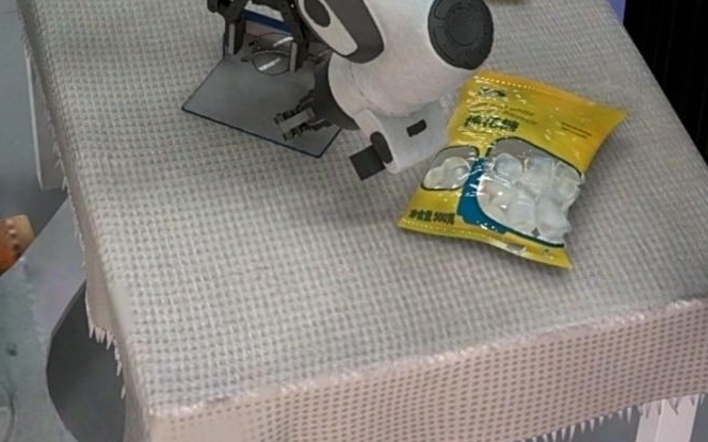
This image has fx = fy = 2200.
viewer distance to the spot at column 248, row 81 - 2.2 m.
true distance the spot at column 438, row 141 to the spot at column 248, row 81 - 0.3 m.
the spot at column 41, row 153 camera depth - 3.1 m.
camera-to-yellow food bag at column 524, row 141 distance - 2.1 m.
